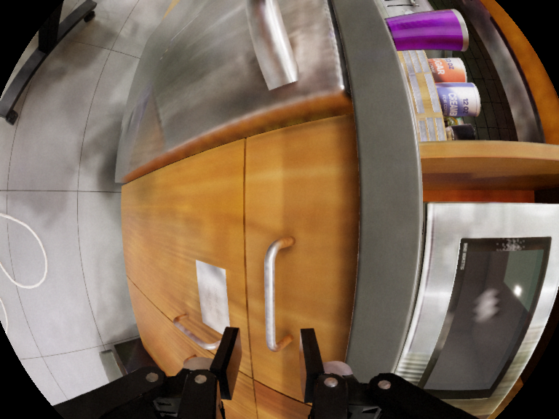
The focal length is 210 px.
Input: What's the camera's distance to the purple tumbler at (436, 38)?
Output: Depth: 18.4 centimetres.
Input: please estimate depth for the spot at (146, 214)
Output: 37.6 centimetres, roughly.
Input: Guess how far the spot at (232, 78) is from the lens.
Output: I'd estimate 18.2 centimetres.
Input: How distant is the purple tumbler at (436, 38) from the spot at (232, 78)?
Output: Somewhere around 34.0 centimetres.
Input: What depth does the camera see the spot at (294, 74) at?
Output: It's about 13.6 centimetres away.
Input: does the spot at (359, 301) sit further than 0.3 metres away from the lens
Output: no
